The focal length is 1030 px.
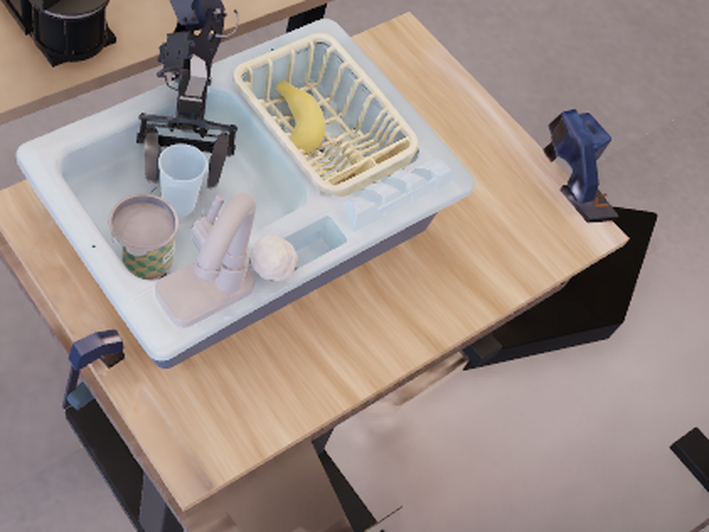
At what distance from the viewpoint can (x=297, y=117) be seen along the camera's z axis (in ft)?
3.65

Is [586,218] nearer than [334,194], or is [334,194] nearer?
[334,194]

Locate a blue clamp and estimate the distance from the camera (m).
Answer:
[111,345], 0.953 m

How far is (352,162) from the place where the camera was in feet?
3.58

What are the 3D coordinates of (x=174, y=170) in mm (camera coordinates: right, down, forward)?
(-183, -97, 1038)

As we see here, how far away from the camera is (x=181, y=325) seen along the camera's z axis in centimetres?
91.7

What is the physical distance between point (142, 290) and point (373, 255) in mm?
268

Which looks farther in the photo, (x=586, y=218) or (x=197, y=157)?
(x=586, y=218)

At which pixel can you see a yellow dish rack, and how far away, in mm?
(401, 157), 1067 mm

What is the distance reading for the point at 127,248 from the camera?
948 millimetres

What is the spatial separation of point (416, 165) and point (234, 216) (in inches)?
12.79

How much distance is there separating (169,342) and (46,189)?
0.660 feet

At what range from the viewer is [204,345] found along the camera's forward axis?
0.99 meters

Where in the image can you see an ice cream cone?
[270,266]

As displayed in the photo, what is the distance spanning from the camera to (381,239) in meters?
1.03

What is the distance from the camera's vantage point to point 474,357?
3.642ft

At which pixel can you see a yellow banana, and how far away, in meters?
[303,140], 1.090 meters

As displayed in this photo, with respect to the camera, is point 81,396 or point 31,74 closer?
point 81,396

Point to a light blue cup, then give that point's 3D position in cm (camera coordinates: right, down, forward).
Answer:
(189,170), at (-16.8, -9.7, 103.9)

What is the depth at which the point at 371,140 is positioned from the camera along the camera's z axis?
1121 mm

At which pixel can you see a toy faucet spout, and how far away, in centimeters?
(239, 211), 80.5 centimeters

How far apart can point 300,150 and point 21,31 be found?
1.359 ft

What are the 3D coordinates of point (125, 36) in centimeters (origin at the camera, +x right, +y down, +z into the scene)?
(-27.8, -27.9, 123.9)
